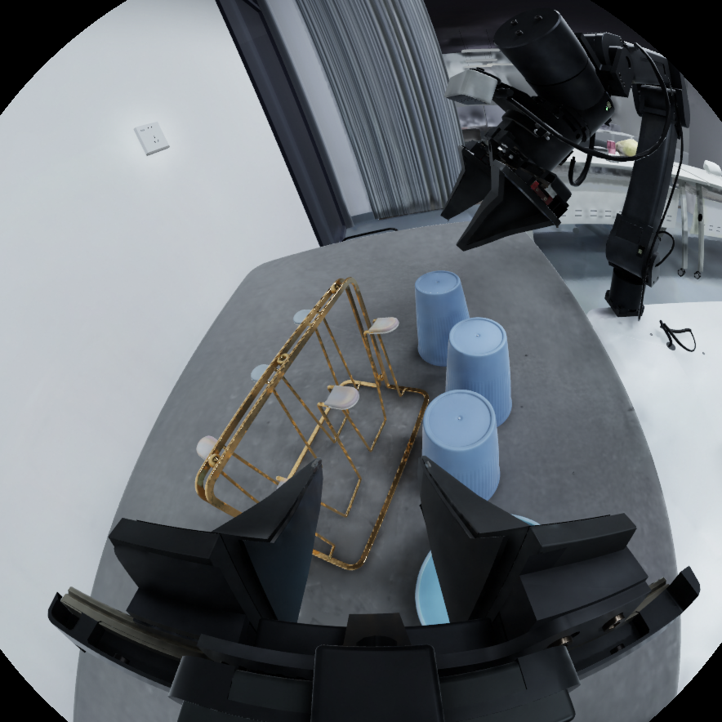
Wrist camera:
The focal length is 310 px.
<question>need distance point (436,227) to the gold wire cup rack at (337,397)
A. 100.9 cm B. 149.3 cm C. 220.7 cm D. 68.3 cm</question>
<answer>D</answer>
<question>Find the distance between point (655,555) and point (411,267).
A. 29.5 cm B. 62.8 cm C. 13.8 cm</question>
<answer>B</answer>
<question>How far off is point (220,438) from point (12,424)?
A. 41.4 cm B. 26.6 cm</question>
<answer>A</answer>
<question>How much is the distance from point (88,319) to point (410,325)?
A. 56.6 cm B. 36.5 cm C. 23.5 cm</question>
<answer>A</answer>
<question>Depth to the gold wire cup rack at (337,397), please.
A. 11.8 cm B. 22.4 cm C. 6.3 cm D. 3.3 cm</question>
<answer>B</answer>
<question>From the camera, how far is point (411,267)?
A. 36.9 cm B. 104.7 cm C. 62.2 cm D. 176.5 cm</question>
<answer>C</answer>
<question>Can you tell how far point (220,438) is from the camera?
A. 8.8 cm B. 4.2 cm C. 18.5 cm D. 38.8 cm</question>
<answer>C</answer>
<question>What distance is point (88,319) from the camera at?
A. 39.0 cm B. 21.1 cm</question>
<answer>A</answer>
